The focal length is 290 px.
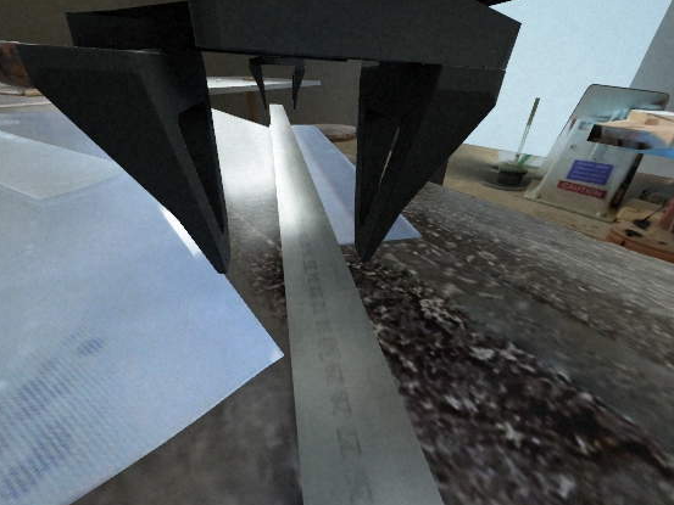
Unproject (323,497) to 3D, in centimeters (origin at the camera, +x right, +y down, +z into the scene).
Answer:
(-0.3, 5.5, 6.8)

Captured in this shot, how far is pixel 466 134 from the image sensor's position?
0.254 feet

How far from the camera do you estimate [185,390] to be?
8.8cm

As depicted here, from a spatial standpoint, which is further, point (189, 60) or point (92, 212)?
point (92, 212)

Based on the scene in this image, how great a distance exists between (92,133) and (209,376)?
0.07 metres

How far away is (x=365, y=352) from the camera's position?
100 mm

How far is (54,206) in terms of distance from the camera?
7.51 inches

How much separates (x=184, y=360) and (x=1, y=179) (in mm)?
251

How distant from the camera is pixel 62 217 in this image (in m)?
0.18

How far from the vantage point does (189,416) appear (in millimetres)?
82

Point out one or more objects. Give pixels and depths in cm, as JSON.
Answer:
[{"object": "long steel ruler", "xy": [341, 484], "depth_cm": 6.9}]

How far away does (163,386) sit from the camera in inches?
3.53

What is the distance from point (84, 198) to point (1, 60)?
2.867 ft

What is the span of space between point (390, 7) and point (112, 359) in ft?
0.42

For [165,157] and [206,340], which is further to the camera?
[206,340]

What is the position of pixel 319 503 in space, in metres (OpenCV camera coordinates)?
(-0.004, 0.056, 0.067)

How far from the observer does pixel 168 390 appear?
0.291ft
